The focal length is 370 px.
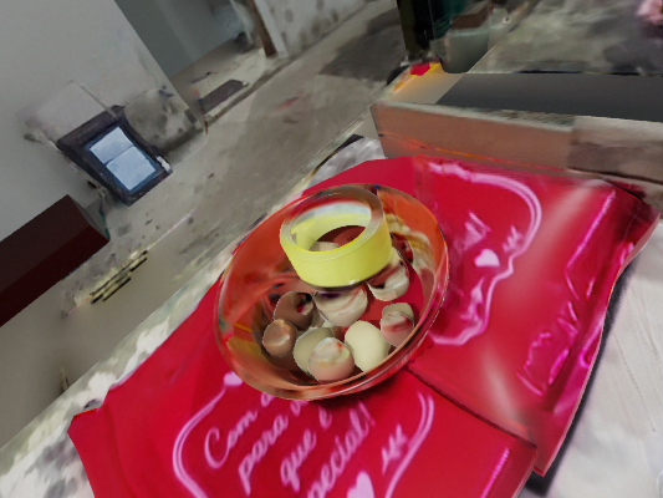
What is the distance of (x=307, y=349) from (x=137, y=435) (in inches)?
8.30

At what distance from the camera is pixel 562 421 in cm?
26.7

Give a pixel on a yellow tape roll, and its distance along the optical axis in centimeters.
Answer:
(304, 228), 37.2 centimeters

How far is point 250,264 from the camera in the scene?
0.388 meters

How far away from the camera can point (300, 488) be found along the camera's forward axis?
0.963 ft

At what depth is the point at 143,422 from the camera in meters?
0.392

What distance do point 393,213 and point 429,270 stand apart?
69 millimetres

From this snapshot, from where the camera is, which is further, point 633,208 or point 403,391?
point 633,208

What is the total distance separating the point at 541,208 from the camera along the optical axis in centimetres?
35.3

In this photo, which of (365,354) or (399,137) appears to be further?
(399,137)

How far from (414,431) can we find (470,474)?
48 millimetres

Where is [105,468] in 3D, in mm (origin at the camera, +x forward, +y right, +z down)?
(391, -233, 227)

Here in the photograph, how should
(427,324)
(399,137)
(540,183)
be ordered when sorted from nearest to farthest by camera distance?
(427,324) → (540,183) → (399,137)

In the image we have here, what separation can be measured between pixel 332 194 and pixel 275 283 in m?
0.121

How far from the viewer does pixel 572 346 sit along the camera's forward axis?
0.945 feet

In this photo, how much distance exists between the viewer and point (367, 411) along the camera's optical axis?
31.1 centimetres

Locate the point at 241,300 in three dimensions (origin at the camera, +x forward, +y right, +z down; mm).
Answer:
(370, -89, 51)

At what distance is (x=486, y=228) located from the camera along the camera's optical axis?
14.29 inches
